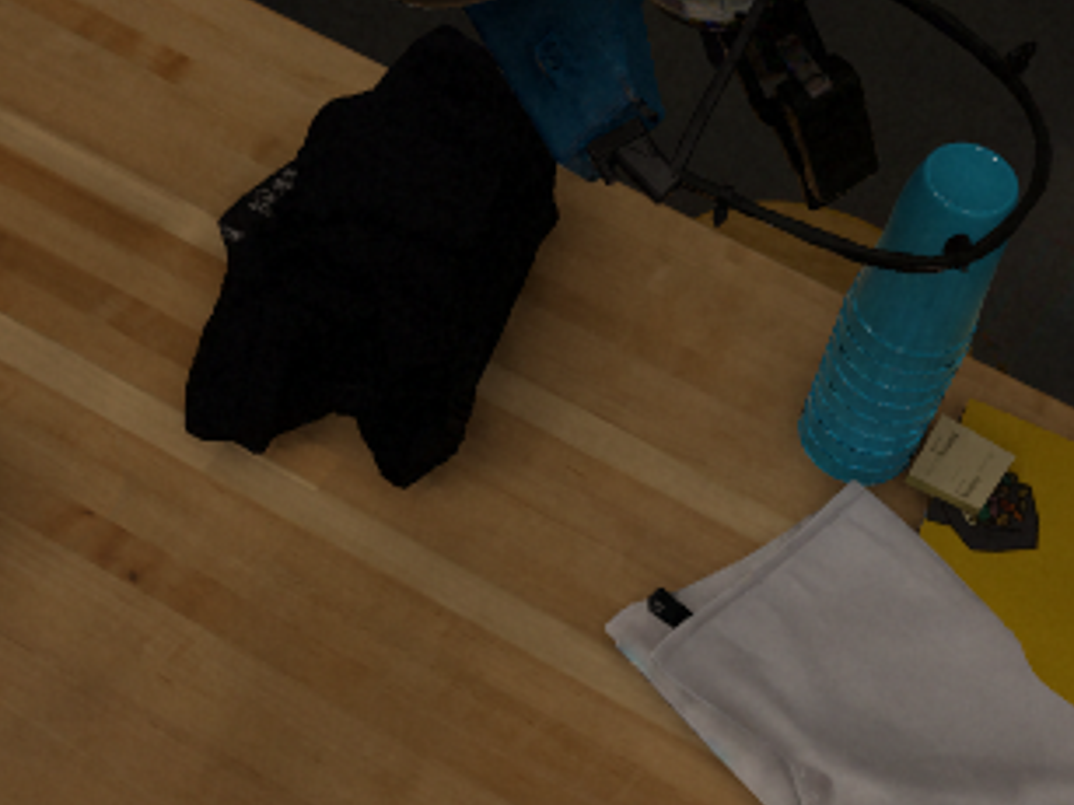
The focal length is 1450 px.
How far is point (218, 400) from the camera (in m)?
0.843
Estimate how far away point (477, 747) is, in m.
0.781
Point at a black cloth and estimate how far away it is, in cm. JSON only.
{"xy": [355, 246], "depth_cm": 80.6}
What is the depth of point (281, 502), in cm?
84.3
